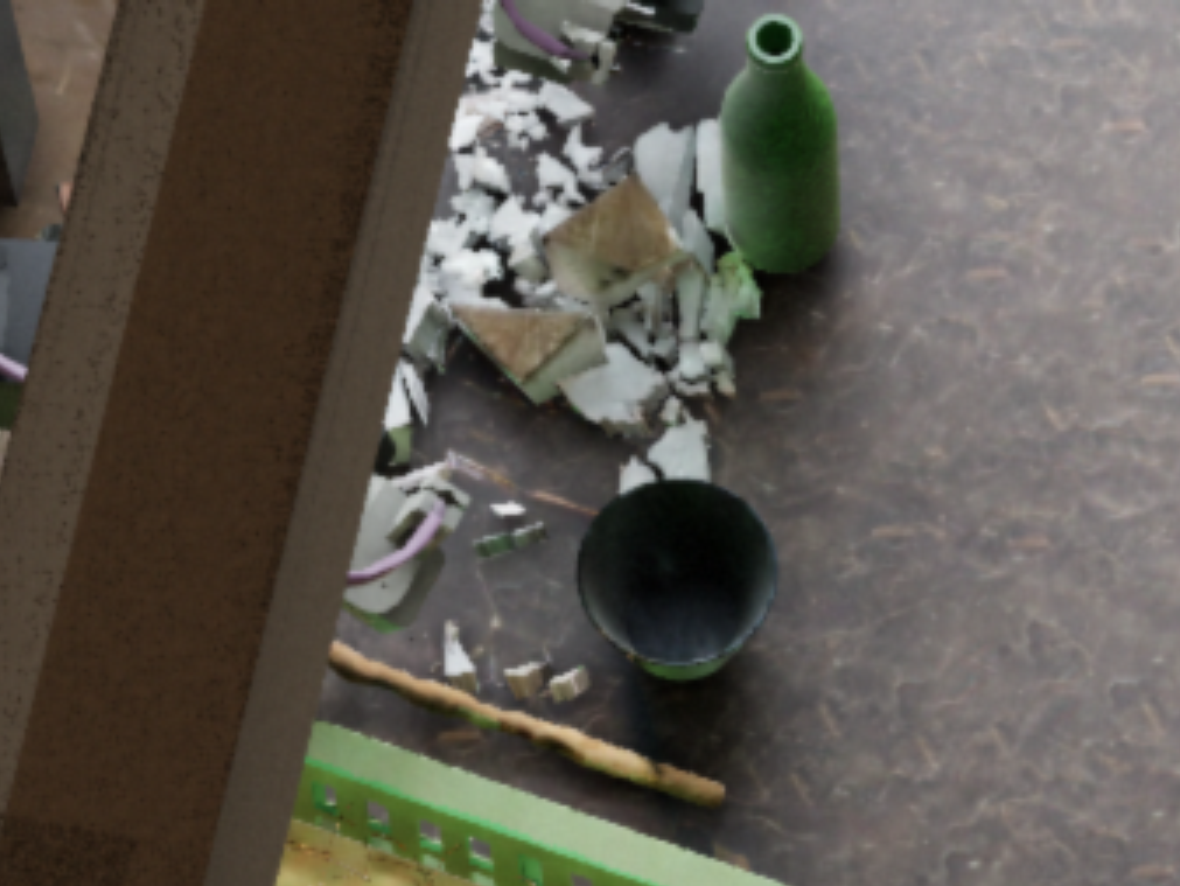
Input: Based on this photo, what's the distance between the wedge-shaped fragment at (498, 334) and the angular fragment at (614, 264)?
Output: ~0.07 metres
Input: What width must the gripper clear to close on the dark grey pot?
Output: Looks like 0.09 metres.
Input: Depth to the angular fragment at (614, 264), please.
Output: Maybe 4.16 metres.
